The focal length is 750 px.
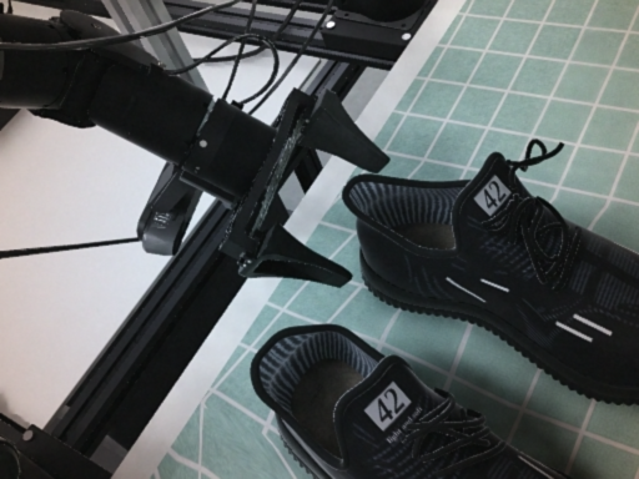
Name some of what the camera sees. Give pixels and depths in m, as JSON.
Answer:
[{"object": "black shoe", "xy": [471, 227], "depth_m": 0.472}]

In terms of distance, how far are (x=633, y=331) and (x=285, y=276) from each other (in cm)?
23.1

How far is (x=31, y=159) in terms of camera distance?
911mm

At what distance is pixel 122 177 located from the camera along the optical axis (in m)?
0.84

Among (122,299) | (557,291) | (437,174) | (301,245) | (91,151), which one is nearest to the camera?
(557,291)

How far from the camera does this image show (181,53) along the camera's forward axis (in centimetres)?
62.6

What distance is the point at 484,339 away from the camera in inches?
21.60

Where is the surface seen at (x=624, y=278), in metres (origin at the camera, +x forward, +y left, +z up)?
(0.474, -0.192, -0.025)

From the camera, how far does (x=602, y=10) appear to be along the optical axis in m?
0.72

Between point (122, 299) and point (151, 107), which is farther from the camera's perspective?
point (122, 299)

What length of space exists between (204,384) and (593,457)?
0.948 feet

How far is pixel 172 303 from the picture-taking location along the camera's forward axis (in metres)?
0.72

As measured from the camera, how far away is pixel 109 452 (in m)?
1.17

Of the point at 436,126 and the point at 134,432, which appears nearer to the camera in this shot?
the point at 436,126

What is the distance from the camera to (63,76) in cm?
47.2

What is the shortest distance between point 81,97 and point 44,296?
1.088ft

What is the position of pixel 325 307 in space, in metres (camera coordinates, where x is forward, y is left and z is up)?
(0.604, -0.004, -0.054)

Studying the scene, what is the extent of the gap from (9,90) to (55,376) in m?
0.34
